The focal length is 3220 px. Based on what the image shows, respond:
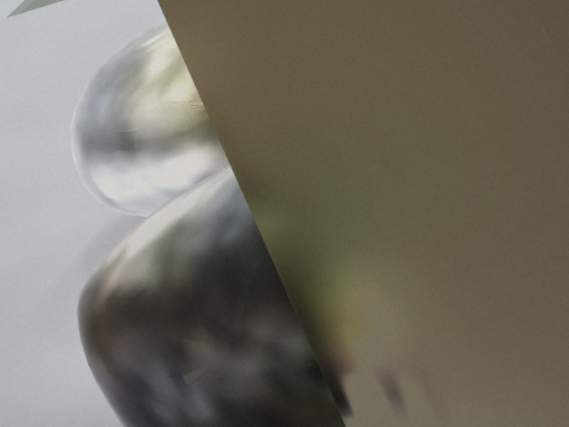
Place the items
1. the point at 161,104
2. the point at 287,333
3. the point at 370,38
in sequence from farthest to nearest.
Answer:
the point at 161,104
the point at 287,333
the point at 370,38

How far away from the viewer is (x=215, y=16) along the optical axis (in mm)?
491

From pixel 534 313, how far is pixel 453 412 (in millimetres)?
24

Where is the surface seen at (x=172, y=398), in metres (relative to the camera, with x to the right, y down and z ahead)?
(-0.020, 0.033, 0.576)

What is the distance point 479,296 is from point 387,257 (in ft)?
0.051

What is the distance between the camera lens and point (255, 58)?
0.492 meters

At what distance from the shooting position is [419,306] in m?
0.501

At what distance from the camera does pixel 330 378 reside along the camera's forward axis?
51.3 centimetres

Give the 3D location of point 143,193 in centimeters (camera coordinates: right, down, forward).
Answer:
(-3.2, -0.5, 72.3)

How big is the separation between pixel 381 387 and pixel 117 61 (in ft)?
0.805

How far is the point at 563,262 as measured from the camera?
48.8 centimetres

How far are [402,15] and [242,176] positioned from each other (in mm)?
40

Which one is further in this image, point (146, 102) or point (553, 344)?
point (146, 102)

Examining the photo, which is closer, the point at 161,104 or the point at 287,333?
the point at 287,333

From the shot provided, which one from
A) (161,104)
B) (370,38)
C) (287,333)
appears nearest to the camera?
(370,38)

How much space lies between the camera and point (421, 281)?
19.64 inches

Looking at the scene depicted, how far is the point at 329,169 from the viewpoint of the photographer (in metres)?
0.496

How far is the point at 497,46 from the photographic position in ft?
1.563

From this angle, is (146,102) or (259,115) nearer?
(259,115)

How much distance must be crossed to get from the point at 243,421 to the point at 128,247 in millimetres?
40

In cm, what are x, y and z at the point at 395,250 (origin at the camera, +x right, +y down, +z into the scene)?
(1.7, 0.6, 49.8)

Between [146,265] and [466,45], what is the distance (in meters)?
0.116

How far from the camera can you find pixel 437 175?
0.489 metres
